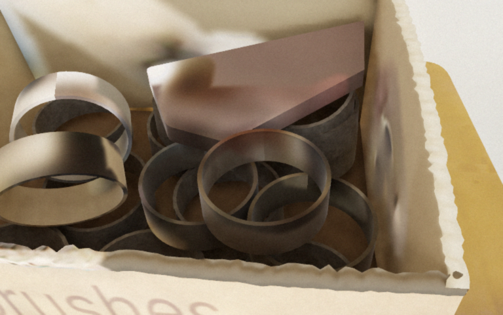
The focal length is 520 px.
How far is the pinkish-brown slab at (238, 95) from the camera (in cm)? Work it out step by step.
Actual size ≈ 15.3 cm
Edge pixels: (159, 113), (364, 68)
Size in pixels = √((364 - 159)² + (113 - 68)²) = 210 px
Distance = focal length × actual size / size in pixels = 520 × 15.3 / 210 = 37.9 cm
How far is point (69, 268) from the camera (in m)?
0.209
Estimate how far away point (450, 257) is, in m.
0.205
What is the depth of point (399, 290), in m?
0.198
